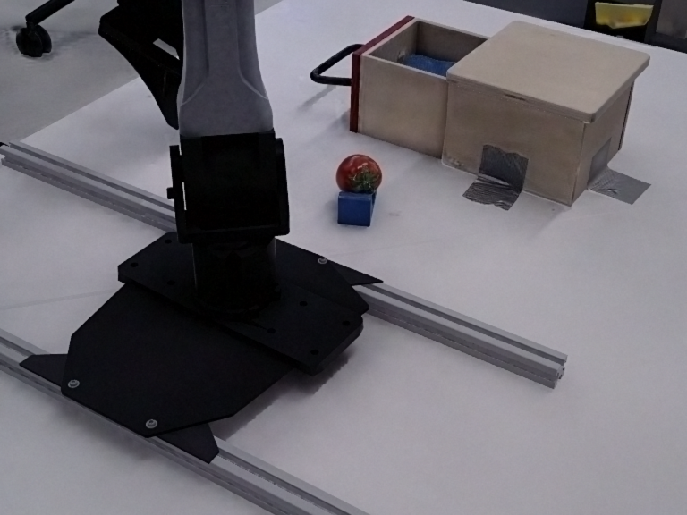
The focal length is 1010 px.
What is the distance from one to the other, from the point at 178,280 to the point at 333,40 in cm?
53.8

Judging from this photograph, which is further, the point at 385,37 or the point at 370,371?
the point at 385,37

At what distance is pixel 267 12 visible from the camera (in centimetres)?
131.0

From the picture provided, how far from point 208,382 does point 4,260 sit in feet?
0.861

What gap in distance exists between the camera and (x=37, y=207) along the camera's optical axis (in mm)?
935

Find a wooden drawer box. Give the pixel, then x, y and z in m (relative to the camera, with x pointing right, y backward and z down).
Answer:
[579, 105], at (0.208, -0.893, -0.135)

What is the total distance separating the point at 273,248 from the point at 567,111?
12.20 inches

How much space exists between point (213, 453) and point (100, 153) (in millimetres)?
450

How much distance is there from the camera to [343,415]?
28.62 inches

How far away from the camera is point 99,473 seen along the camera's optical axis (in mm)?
679

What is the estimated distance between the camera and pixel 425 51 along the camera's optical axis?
1091 millimetres

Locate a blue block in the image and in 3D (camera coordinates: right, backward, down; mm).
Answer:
[349,214], at (5, -912, -39)

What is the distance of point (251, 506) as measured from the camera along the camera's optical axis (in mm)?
659

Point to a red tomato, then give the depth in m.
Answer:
[360, 176], 0.904 m

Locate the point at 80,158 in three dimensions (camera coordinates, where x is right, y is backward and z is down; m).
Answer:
(-0.261, -1.007, -0.098)

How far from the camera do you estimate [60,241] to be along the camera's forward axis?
892 mm

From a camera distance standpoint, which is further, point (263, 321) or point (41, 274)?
point (41, 274)

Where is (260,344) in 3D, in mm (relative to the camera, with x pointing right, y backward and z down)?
(-61, -744, 64)

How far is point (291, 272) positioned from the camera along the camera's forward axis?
2.695 ft

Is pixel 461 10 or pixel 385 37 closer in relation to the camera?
pixel 385 37
